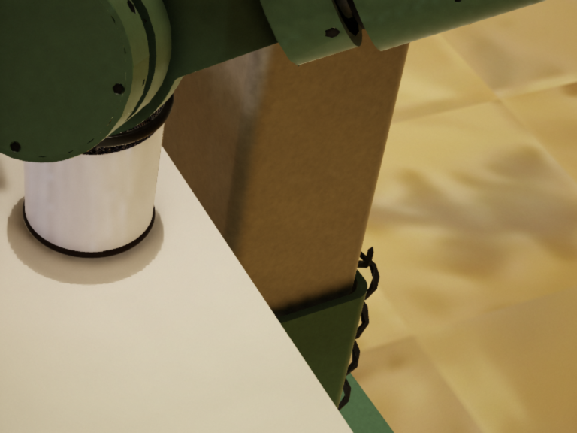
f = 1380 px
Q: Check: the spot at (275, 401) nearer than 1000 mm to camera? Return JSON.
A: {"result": true}
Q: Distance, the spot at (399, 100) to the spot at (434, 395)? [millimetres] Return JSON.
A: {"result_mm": 758}
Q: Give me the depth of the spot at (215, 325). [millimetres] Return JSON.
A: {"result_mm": 810}
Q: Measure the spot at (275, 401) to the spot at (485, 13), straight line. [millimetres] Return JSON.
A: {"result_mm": 354}
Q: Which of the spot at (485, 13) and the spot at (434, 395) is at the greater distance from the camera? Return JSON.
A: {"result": "spot at (434, 395)"}
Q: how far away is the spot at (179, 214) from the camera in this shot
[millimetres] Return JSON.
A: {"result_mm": 877}
